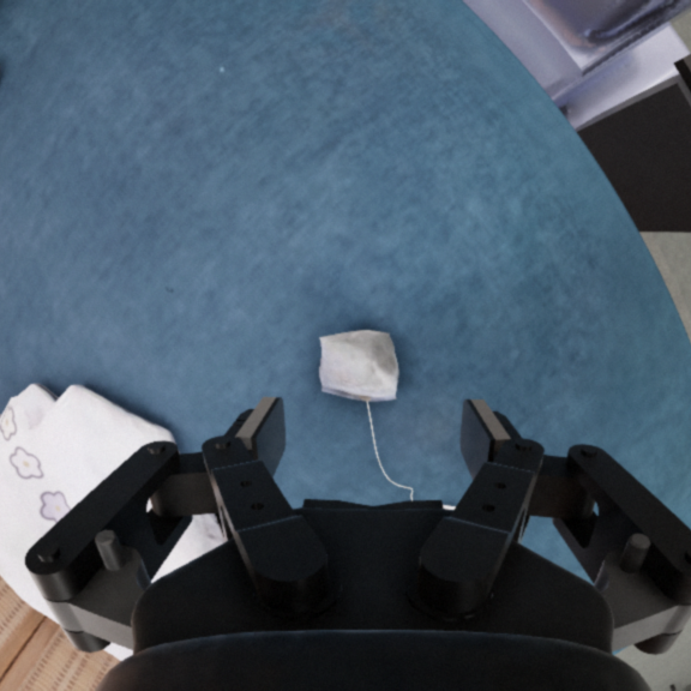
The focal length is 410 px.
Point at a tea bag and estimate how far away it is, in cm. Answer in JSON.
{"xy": [355, 367], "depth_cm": 22.8}
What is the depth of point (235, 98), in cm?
22.0
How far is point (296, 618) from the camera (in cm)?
5.2
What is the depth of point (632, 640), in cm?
5.5
